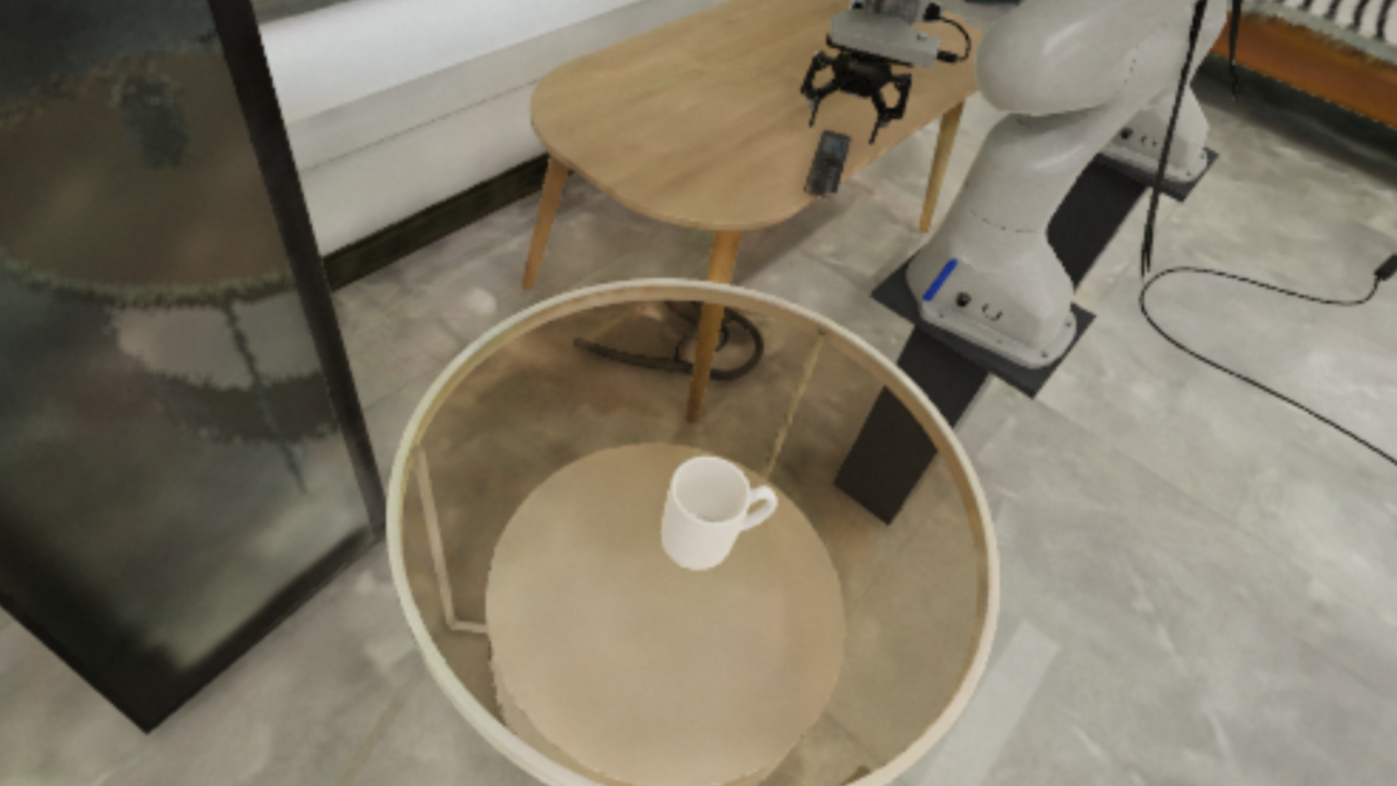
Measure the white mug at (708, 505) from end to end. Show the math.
Actual size ≈ 10.1 cm
Edges: (664, 550), (740, 474)
Size in the image = √((740 - 664)² + (550 - 474)²) = 107 px
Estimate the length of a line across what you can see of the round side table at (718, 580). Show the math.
Actual size ≈ 59.0 cm
Edges: (477, 339), (906, 768)
Size in the image = √((906 - 477)² + (768 - 339)²) = 607 px
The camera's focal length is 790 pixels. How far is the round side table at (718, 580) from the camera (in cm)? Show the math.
Depth = focal length · actual size / size in the image = 790 · 59.0 / 607 = 76.8 cm
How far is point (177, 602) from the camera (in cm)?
89.4
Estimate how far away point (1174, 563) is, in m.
1.345
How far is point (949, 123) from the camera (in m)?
1.657
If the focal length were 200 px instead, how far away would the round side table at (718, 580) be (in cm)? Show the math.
Depth = focal length · actual size / size in the image = 200 · 59.0 / 607 = 19.4 cm
